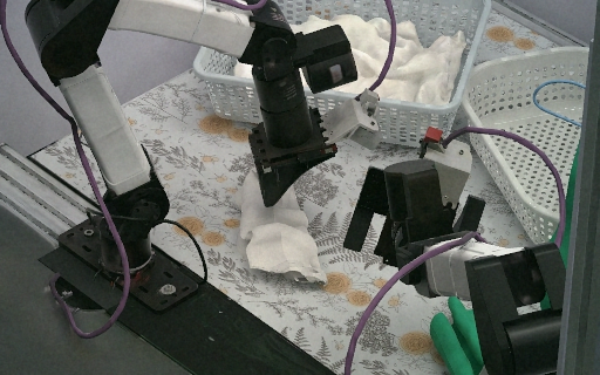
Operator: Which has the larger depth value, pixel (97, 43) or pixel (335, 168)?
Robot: Pixel (335, 168)
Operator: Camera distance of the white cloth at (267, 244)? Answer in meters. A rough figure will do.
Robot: Around 2.9 m
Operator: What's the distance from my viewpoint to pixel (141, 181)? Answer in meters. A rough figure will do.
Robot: Around 2.8 m
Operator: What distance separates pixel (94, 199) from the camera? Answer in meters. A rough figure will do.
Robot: Around 3.1 m
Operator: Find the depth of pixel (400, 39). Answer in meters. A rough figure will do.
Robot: Around 3.2 m
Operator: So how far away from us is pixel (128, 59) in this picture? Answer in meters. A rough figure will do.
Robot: Around 3.3 m
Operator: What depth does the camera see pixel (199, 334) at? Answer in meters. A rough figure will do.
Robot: Around 2.8 m
